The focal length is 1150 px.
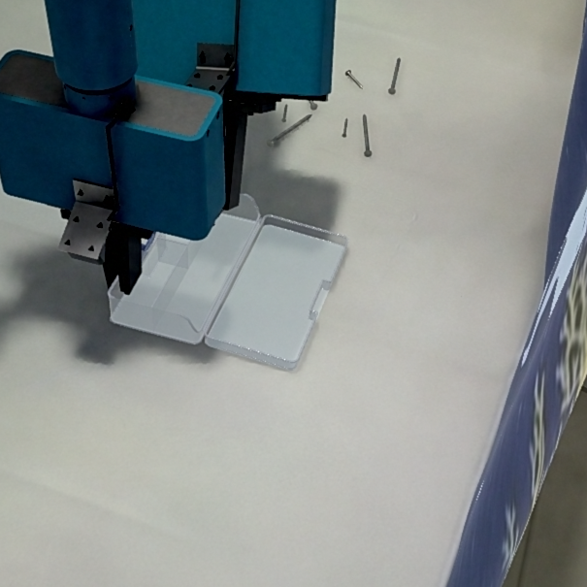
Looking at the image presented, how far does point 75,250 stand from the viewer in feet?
2.33

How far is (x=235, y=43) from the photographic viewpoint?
760mm

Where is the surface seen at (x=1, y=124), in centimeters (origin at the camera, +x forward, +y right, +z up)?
(69.7, -17.7, 10.2)

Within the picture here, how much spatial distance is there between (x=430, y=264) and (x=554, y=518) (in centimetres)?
84.9

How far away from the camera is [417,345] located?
0.80m

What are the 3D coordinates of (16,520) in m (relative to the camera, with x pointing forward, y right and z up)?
(0.679, -0.164, -0.135)

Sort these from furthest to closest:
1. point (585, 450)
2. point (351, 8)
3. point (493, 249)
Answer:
point (585, 450) > point (351, 8) > point (493, 249)

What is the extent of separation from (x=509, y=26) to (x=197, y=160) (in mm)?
536

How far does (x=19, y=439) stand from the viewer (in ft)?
2.37

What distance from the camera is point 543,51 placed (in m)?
1.07

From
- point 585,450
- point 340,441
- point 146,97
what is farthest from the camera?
point 585,450

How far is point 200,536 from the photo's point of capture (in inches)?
26.68

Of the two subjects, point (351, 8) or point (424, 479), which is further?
point (351, 8)

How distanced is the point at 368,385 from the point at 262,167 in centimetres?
24.1

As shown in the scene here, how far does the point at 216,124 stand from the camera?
0.68 meters

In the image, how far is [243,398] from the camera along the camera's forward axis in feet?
2.48

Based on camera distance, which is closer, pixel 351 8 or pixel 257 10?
pixel 257 10

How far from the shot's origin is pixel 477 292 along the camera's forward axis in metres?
0.84

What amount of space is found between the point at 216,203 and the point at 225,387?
125 mm

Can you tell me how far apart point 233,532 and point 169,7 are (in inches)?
13.86

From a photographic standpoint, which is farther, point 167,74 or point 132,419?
point 167,74

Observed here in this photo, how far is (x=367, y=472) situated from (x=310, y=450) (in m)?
0.04

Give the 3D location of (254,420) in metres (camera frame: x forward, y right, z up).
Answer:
(0.742, -0.025, -0.082)
